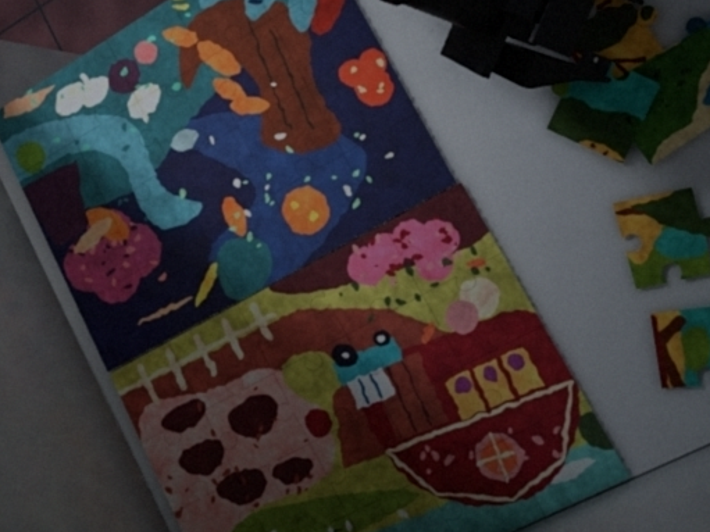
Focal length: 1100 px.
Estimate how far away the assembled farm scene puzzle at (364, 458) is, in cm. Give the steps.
Actual size ≈ 8.1 cm
Edges: (338, 409), (394, 512)
Size in the image = √((394 - 338)² + (512 - 409)²) = 117 px
Distance = focal length · actual size / size in the image = 1100 · 8.1 / 117 = 76.2 cm
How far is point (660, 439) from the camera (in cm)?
73.2
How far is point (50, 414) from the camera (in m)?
0.804
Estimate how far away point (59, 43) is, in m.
1.707
